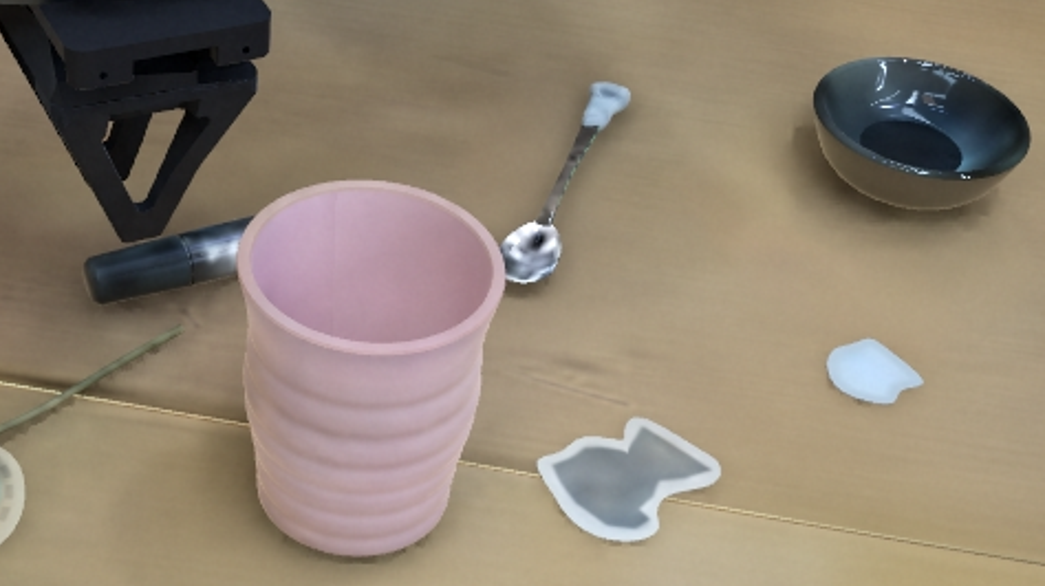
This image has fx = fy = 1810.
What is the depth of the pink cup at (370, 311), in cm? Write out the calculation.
Physical size: about 12.0 cm
Edges: (370, 180), (370, 554)
Apparent size = 554 - 180 = 374 px
Depth = focal length * physical size / apparent size = 1810 * 12.0 / 374 = 58.1 cm
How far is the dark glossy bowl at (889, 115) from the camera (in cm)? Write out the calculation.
Physical size: about 9.2 cm
Edges: (817, 133), (1031, 133)
Apparent size = 1031 - 817 = 214 px
Depth = focal length * physical size / apparent size = 1810 * 9.2 / 214 = 77.8 cm
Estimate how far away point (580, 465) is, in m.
0.64
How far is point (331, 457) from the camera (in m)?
0.55
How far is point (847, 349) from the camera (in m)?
0.70
